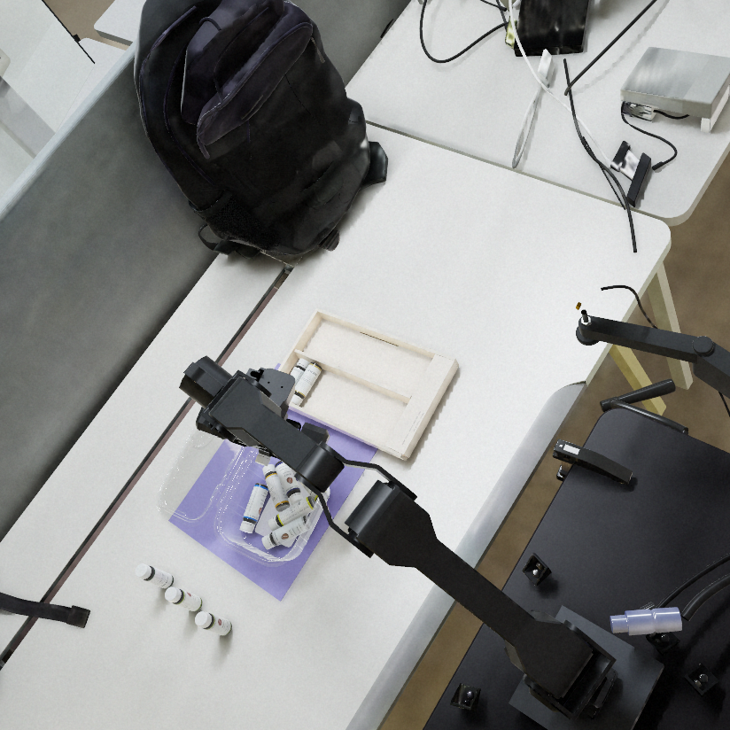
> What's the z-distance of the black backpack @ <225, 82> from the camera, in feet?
4.3
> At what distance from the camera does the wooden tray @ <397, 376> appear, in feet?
4.6
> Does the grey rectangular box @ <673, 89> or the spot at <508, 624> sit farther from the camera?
grey rectangular box @ <673, 89>
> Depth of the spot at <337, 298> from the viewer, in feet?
5.0
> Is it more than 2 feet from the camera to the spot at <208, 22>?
Yes
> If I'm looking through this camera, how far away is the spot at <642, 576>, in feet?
3.7
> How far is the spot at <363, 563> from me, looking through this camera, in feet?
4.2
